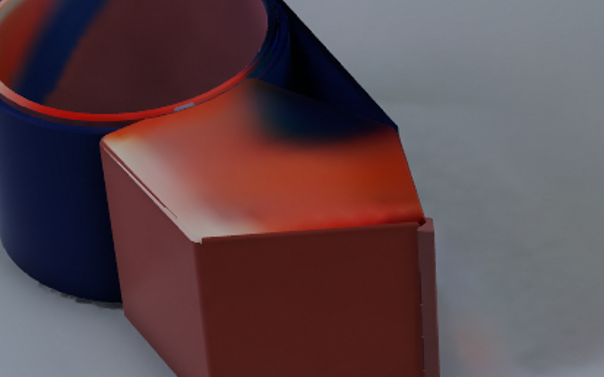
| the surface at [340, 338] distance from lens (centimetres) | 53.1 |
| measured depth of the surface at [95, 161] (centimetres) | 55.4 |
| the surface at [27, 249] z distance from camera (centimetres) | 58.5 |
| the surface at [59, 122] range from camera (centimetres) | 55.3 |
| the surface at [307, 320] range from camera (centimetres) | 52.7 |
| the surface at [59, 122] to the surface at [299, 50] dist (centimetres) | 6.8 |
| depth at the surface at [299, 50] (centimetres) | 58.3 |
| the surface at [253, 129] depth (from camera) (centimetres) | 54.3 |
